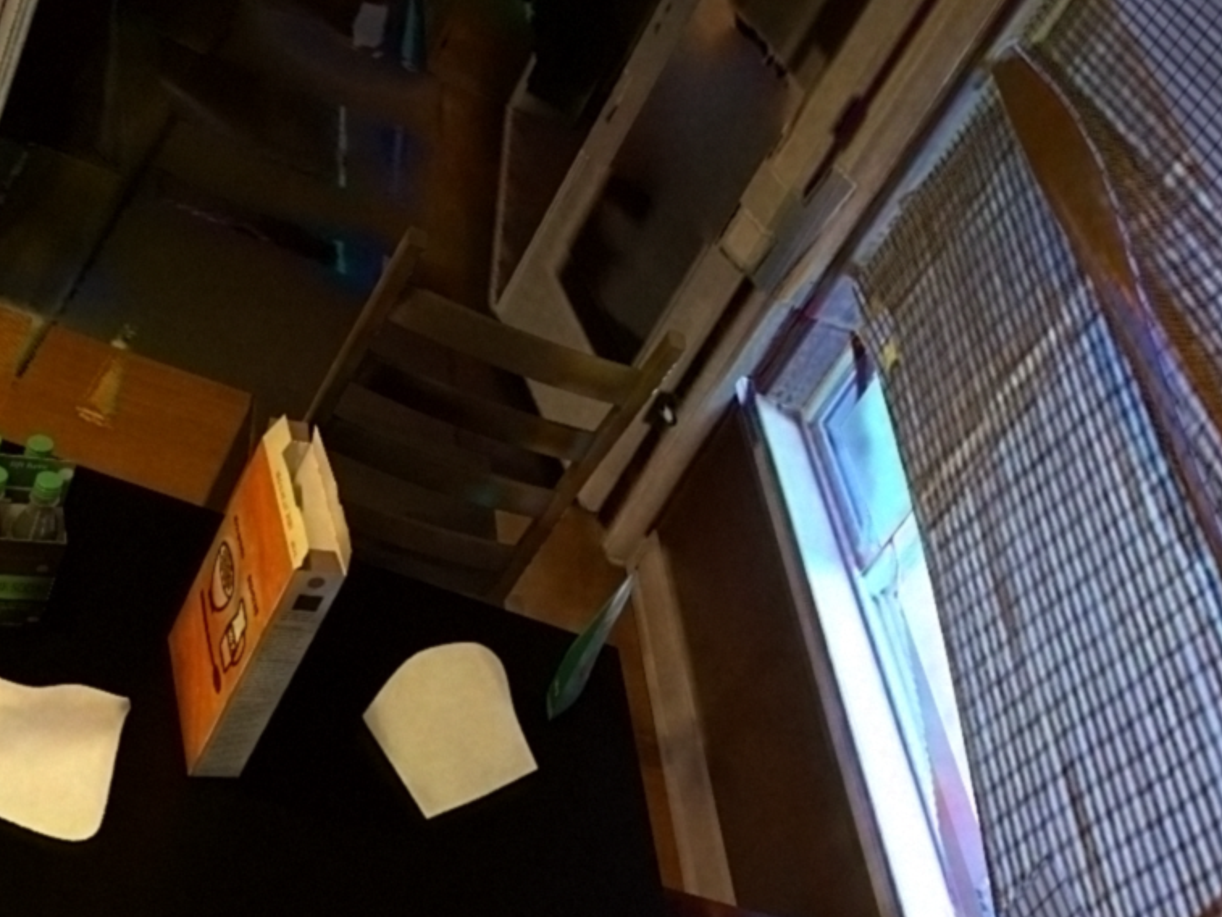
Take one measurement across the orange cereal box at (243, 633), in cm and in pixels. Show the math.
Actual size ≈ 33.5 cm
Edges: (185, 759), (326, 458)
Apparent size = √((326 - 185)² + (759 - 458)²) = 332 px
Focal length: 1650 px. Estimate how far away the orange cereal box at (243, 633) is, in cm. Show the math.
Depth = focal length · actual size / apparent size = 1650 · 33.5 / 332 = 166.5 cm
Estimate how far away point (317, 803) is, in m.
1.690
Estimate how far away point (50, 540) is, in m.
1.643
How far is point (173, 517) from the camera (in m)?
1.927
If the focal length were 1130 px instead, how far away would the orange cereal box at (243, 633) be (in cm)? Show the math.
Depth = focal length · actual size / apparent size = 1130 · 33.5 / 332 = 114.0 cm
